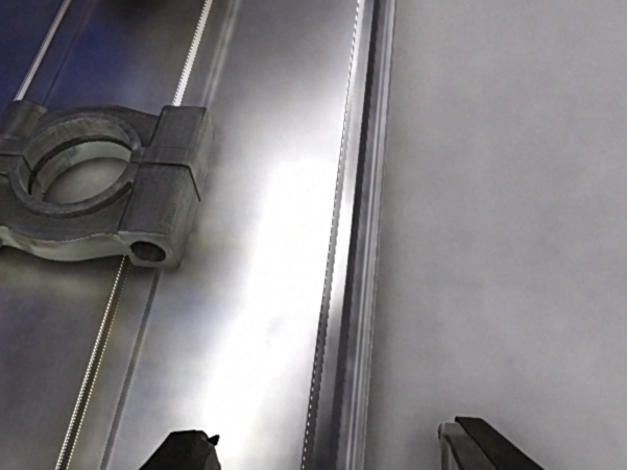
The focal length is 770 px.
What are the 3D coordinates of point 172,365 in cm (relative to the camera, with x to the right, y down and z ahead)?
(-2.8, 2.6, 15.0)

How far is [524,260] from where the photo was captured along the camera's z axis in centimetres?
16.2

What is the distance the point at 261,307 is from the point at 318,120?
55 millimetres

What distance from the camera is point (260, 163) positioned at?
0.182 metres

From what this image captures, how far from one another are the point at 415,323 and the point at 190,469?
0.067m

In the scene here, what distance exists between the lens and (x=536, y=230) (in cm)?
16.6

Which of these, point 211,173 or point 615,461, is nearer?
point 615,461

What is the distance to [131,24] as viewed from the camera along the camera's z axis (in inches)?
8.67

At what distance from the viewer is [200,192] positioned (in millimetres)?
173

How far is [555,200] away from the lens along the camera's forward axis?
171 mm

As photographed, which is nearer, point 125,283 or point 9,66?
point 125,283

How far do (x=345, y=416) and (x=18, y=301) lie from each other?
7.7cm

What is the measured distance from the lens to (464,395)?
0.144 m

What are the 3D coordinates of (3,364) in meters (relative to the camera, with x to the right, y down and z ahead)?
(-0.062, 0.026, 0.153)

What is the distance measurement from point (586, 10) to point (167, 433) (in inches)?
6.18

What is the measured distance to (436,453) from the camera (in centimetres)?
13.7

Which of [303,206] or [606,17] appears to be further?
[606,17]
